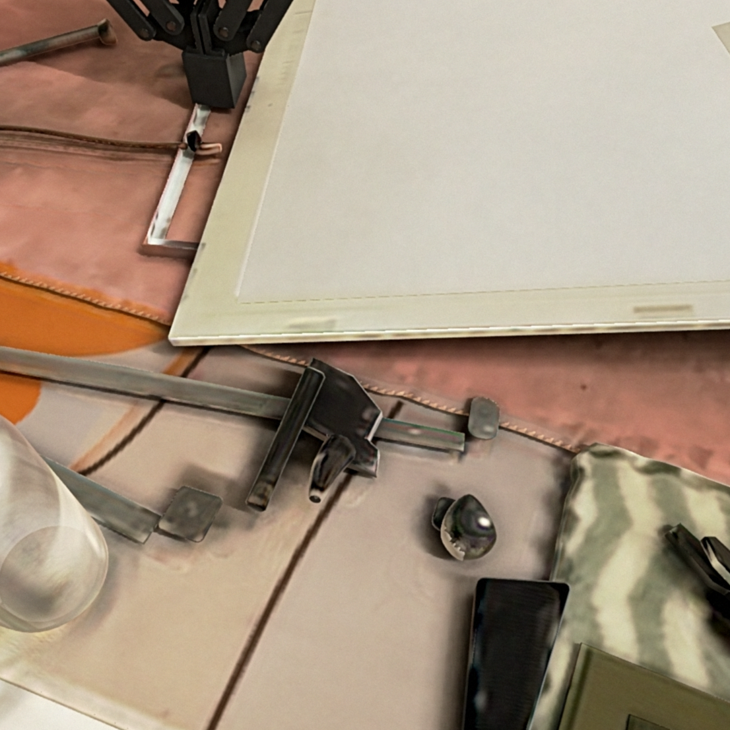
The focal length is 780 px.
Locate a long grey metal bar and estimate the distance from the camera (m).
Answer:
(76, 366), 0.219 m

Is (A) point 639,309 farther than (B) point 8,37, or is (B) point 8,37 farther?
(B) point 8,37

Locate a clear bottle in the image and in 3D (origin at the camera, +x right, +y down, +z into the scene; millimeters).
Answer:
(24, 550), at (-66, 36, 150)

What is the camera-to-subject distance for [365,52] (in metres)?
0.267

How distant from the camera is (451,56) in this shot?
0.835ft

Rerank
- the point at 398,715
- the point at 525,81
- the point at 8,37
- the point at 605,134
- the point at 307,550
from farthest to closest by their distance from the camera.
the point at 8,37, the point at 525,81, the point at 605,134, the point at 307,550, the point at 398,715

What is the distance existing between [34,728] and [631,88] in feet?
0.745

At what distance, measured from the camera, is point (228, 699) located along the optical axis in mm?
175

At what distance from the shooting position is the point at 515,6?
0.858ft

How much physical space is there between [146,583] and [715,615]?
13.5cm

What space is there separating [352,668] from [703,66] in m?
0.190

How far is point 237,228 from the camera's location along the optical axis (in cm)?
23.2

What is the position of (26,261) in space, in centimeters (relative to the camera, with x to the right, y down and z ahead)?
(-10.4, -3.2, 24.1)

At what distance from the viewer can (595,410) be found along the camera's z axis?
21.0 centimetres

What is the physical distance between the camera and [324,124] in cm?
25.0

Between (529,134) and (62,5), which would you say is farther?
(62,5)

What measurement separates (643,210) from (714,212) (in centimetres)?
1.7

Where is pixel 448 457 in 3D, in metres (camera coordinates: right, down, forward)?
(0.022, 0.025, 0.207)

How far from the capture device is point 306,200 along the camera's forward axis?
0.759 ft
